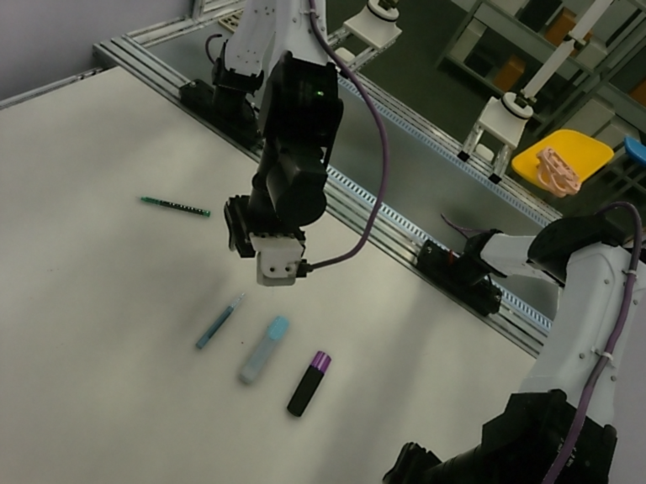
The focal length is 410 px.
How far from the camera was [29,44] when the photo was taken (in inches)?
29.60

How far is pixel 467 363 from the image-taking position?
2.541 ft

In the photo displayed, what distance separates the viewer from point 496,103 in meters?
1.326

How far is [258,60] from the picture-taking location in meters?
0.725

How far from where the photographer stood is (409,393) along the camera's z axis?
0.688 metres

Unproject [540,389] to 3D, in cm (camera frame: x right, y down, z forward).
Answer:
(19.1, 13.0, 36.5)

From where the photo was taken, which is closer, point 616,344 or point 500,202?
point 616,344

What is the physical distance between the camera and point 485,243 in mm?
744

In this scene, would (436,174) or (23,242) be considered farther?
(436,174)

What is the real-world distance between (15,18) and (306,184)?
65.7 cm

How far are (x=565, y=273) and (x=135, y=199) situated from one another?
0.648 m

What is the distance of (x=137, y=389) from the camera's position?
1.752 ft

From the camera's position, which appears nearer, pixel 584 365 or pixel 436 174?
pixel 584 365

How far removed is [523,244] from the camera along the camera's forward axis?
2.037 ft

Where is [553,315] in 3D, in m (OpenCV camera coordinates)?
(0.534, 0.170, 0.959)

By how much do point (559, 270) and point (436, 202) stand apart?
1.806ft

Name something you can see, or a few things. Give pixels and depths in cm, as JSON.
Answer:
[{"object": "light blue pen cap", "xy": [277, 328], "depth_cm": 64.3}, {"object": "black highlighter", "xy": [295, 405], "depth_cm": 58.8}, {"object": "light blue highlighter", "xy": [256, 363], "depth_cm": 60.0}, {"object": "green pen", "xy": [207, 213], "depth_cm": 72.8}]

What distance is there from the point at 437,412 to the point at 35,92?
2.983 feet
